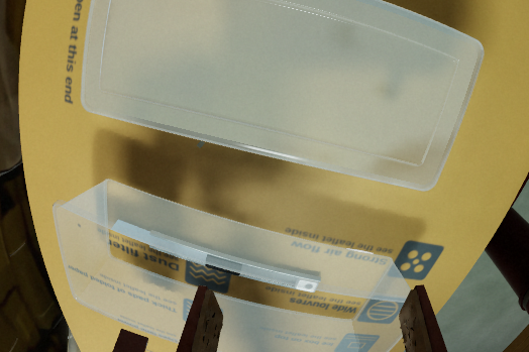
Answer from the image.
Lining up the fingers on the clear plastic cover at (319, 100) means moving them 6 mm to the right and 37 mm up.
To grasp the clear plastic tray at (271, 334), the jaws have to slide left.
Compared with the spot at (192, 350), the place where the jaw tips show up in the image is higher.
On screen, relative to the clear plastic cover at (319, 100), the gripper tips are lower.
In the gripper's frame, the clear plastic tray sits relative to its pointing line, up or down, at 164 mm down.
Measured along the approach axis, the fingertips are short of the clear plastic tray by 61 mm.
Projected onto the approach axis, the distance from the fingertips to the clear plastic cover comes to 125 mm.
